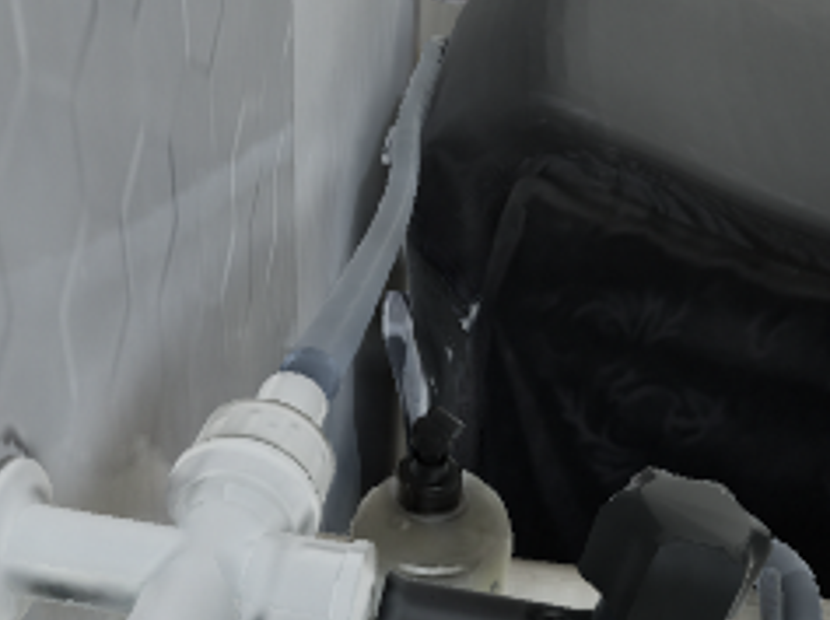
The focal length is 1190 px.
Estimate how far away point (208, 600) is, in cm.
21.5
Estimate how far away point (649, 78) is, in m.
0.72
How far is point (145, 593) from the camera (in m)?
0.22
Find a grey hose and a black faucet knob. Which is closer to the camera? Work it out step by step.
Grey hose: at (323, 352), depth ≈ 27.5 cm
Black faucet knob: at (649, 576), depth ≈ 18.7 cm
Comparison: 18.7 < 27.5
Closer: black faucet knob
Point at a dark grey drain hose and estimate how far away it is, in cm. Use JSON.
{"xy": [796, 597], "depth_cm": 55.9}
